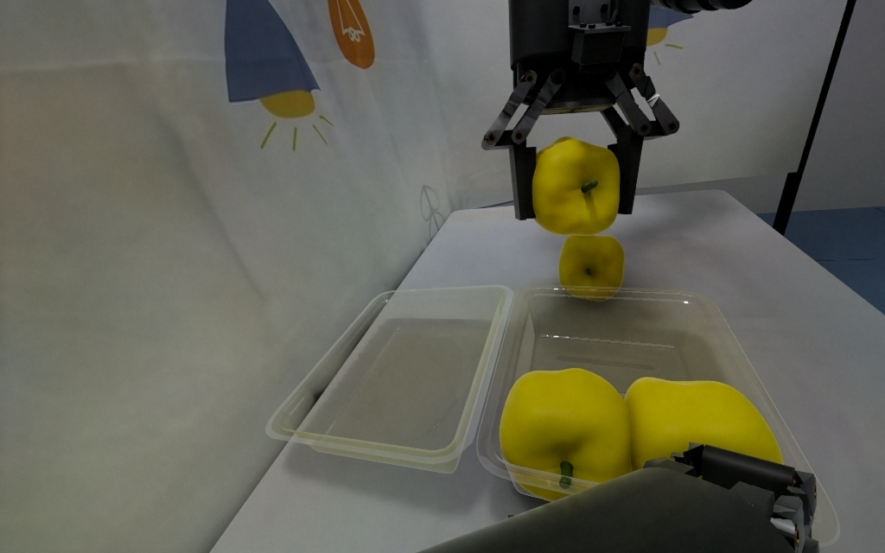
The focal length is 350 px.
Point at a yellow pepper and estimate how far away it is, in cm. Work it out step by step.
Position in the image: (581, 171)
Edges: (576, 138), (576, 234)
Apparent size = 234 - 138 = 96 px
Real size ≈ 7.2 cm
Distance from the camera = focal length × real size / apparent size = 350 × 7.2 / 96 = 26.2 cm
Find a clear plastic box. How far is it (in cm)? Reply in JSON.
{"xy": [372, 383], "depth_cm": 34.8}
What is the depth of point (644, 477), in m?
0.081
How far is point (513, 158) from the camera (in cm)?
26.8
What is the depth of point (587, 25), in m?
0.231
